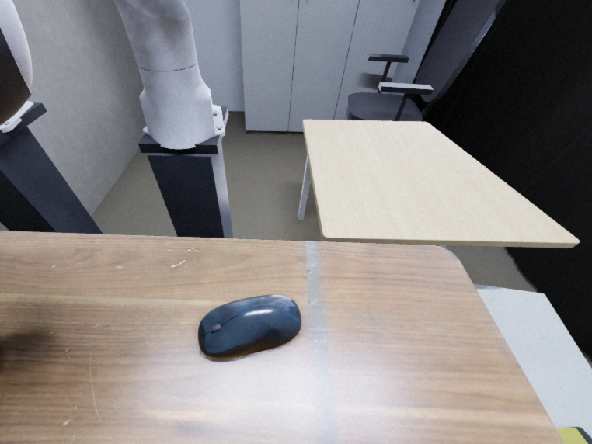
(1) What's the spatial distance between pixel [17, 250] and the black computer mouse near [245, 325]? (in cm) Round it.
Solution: 37
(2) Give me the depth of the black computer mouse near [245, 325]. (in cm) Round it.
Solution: 25
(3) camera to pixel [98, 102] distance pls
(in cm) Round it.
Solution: 159
